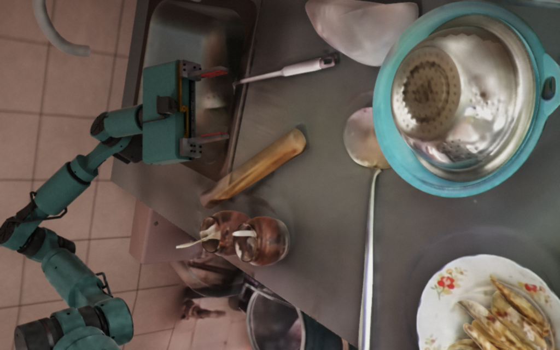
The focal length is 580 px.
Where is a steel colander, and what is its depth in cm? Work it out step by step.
Location: (462, 104)
Opposite edges: (409, 147), (527, 49)
Size in pixels = sqrt((527 - 409)^2 + (147 - 49)^2) = 153 px
Actual size: about 16.0 cm
Distance = focal length * actual size / size in pixels = 580 * 16.0 / 153 = 60.7 cm
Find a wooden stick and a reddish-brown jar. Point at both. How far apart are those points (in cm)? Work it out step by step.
Wooden stick: at (280, 157), depth: about 97.5 cm
Reddish-brown jar: at (266, 245), depth: about 95.3 cm
Offset across the image: about 14.6 cm
Depth offset = 97.5 - 95.3 = 2.2 cm
Total distance = sqrt(offset across the image^2 + depth offset^2) = sqrt(14.6^2 + 2.2^2) = 14.8 cm
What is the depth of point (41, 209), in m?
1.050
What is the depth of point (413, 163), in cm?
72.2
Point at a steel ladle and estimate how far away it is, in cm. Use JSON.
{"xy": [359, 149], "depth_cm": 87.3}
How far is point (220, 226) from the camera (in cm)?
101.7
